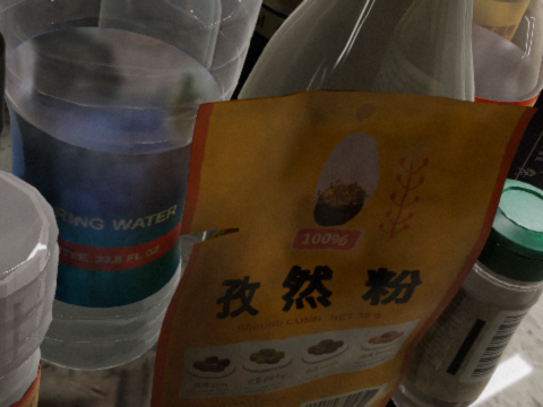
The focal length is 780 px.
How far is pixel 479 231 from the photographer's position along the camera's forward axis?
0.887 ft

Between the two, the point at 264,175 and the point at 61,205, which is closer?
the point at 264,175

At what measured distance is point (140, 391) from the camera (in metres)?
0.327

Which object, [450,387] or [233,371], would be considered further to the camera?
[450,387]

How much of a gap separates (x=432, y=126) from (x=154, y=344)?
0.171 metres

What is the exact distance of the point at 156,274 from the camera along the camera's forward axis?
0.307 m

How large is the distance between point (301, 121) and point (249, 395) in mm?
114

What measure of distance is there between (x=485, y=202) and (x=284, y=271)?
0.072 metres

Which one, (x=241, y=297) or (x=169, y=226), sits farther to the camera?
(x=169, y=226)

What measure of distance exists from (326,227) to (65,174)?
8.8cm

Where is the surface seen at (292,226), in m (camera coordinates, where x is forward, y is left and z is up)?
(0.249, -0.007, -0.007)

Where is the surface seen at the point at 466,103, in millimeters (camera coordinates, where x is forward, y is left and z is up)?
(237, -59, 30)

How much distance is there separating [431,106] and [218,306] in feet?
0.308

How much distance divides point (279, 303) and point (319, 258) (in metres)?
0.021

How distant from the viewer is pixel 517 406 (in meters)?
0.370

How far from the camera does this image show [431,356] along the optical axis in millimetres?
320

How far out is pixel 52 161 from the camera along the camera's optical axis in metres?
0.256

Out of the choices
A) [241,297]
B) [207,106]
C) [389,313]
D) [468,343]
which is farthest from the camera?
[468,343]

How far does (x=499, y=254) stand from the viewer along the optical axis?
28.1 cm

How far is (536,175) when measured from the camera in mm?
430

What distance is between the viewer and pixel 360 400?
1.050ft

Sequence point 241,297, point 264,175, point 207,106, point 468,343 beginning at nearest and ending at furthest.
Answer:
point 207,106 < point 264,175 < point 241,297 < point 468,343

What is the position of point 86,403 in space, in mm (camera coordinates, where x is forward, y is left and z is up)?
(317, 75, -81)
